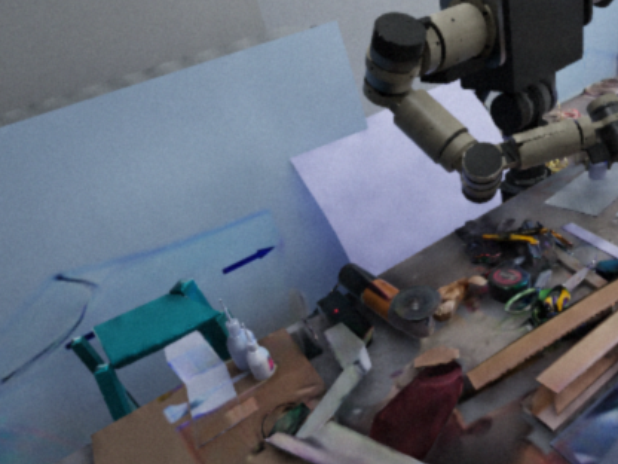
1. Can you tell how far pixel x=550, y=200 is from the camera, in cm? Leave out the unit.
114.9
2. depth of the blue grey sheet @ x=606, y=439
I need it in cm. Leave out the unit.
60.4
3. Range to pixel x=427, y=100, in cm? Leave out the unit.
97.4
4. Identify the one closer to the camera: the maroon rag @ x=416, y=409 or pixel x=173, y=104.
maroon rag @ x=416, y=409
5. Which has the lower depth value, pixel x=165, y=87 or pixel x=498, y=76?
pixel x=498, y=76
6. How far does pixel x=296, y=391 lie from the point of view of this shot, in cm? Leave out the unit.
83.8
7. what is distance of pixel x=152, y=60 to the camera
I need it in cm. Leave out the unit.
203.6
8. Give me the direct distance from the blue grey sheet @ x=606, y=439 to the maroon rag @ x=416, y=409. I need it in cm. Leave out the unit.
26.7
